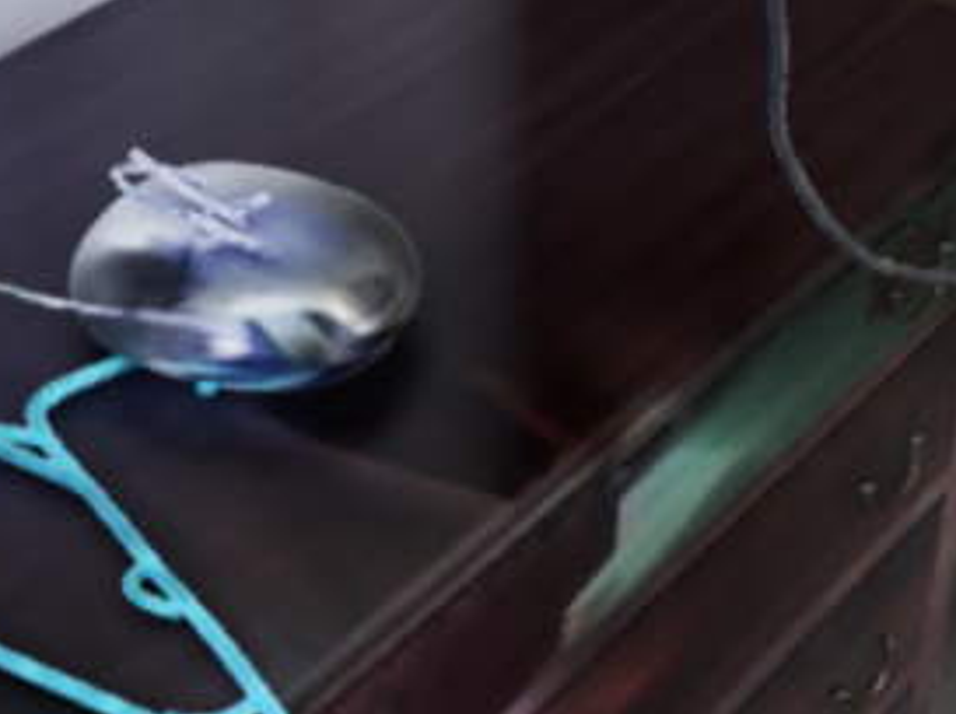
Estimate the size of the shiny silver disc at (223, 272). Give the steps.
Actual size ~ 16.5 cm
Endpoints: (80, 244), (412, 310)
Size in pixels = sqrt((412 - 80)**2 + (310 - 244)**2) = 338 px
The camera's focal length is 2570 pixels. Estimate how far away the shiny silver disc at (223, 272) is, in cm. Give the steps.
Distance from the camera = focal length * actual size / size in pixels = 2570 * 16.5 / 338 = 125.5 cm
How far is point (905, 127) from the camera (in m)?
1.47
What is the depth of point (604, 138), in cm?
144.6
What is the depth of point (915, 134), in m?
1.47
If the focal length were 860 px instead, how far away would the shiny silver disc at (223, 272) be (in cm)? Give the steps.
Distance from the camera = focal length * actual size / size in pixels = 860 * 16.5 / 338 = 42.0 cm
